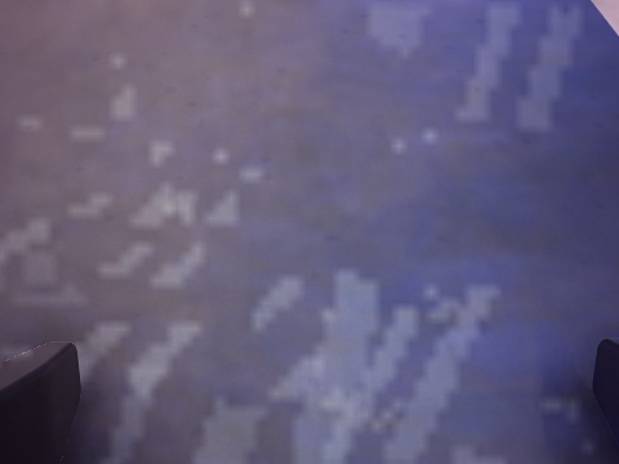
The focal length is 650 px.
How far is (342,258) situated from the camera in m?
0.14

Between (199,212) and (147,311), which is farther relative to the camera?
(199,212)

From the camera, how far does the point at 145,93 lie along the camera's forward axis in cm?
18.0

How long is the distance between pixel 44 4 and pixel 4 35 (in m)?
0.02

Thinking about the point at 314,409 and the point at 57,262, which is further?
the point at 57,262

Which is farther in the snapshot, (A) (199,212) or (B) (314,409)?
(A) (199,212)

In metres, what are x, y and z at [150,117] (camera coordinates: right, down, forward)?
(-0.043, -0.031, 0.172)

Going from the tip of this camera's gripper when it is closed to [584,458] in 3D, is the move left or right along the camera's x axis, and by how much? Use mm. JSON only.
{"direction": "right", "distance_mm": 40}

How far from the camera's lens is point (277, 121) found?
0.17m

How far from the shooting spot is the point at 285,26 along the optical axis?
0.690 feet

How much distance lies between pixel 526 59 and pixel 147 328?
5.57 inches

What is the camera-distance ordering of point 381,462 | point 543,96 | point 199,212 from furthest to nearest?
point 543,96 > point 199,212 > point 381,462

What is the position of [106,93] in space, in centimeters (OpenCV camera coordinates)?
(-5.7, -3.9, 18.0)

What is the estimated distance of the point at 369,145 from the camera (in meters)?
0.17

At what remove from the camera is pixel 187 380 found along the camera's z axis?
0.11 m

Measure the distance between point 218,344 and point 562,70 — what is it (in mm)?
137

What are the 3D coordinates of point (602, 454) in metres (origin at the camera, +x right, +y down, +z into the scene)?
(0.048, 0.036, 0.107)

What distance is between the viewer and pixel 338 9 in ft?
0.72

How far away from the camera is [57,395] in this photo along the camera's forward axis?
95mm

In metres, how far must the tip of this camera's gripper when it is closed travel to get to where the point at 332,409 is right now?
0.008

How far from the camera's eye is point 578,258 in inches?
5.48

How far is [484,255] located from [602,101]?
0.07 m

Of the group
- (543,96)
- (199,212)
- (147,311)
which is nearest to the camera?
(147,311)

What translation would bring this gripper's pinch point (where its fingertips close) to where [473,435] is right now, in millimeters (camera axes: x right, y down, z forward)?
(23, 10, 0)

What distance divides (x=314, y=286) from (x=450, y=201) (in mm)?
42

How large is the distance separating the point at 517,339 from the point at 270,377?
47 millimetres
